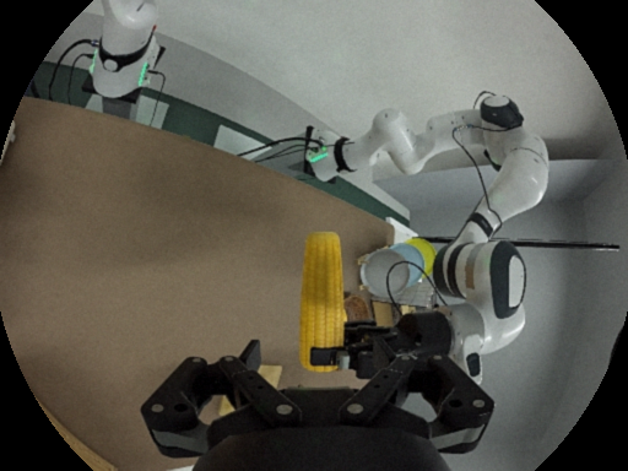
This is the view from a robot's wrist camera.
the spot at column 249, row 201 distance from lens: 483 mm.
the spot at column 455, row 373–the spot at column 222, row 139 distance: 1391 mm.
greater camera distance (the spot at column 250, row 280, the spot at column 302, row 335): The spot at column 250, row 280.
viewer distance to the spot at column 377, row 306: 897 mm.
